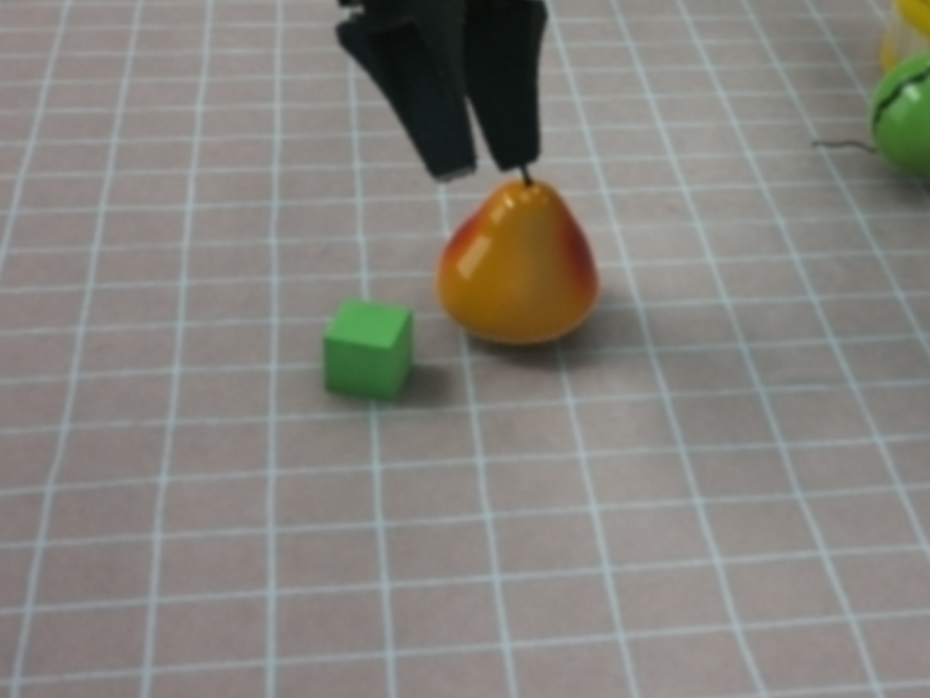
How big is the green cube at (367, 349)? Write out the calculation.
True size ~ 4.5 cm
Edges: (359, 398), (375, 304)
Apparent size = sqrt((375 - 359)**2 + (398 - 304)**2) = 95 px
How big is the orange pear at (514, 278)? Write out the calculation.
True size ~ 7.7 cm
Edges: (464, 329), (575, 218)
Apparent size = sqrt((575 - 464)**2 + (329 - 218)**2) = 157 px
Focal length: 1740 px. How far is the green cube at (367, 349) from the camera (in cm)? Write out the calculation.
Distance from the camera = focal length * true size / apparent size = 1740 * 4.5 / 95 = 82.4 cm
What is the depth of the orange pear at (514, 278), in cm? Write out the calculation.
Distance from the camera = focal length * true size / apparent size = 1740 * 7.7 / 157 = 85.3 cm
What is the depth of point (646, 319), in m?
0.90
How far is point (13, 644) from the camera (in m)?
0.68
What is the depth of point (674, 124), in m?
1.09
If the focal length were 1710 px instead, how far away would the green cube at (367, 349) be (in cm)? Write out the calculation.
Distance from the camera = focal length * true size / apparent size = 1710 * 4.5 / 95 = 81.0 cm
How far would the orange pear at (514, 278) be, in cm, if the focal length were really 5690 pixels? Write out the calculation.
Distance from the camera = focal length * true size / apparent size = 5690 * 7.7 / 157 = 279.1 cm
